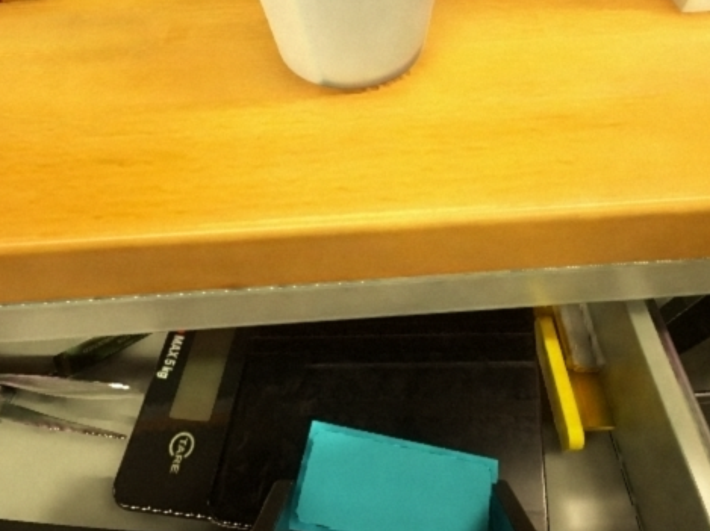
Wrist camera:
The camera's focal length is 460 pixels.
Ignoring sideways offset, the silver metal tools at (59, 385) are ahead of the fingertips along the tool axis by 7 cm.
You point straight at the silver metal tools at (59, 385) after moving 16 cm to the left and 2 cm up.
